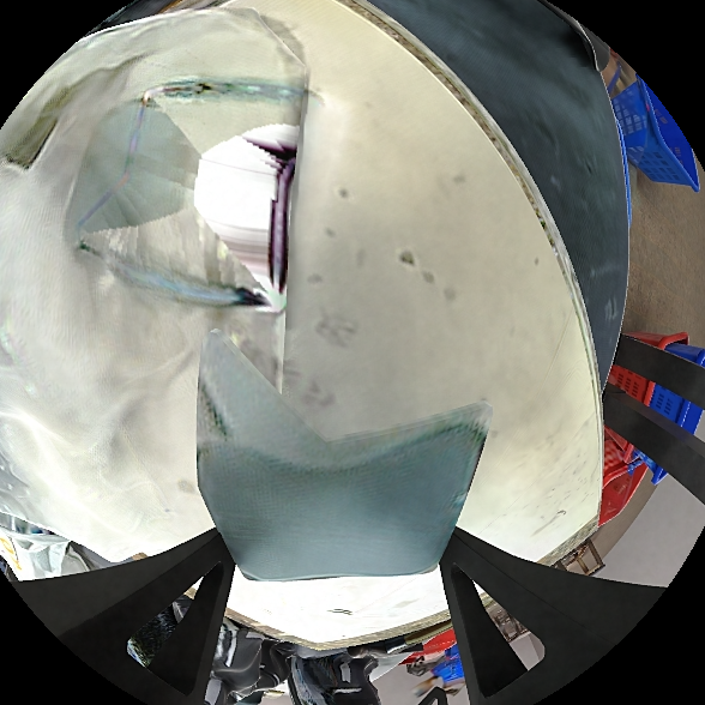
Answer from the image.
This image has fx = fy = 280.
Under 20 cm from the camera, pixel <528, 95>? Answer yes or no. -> Yes
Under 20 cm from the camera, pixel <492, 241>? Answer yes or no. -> Yes
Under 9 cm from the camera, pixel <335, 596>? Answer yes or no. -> No
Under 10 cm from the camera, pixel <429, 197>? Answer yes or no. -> Yes
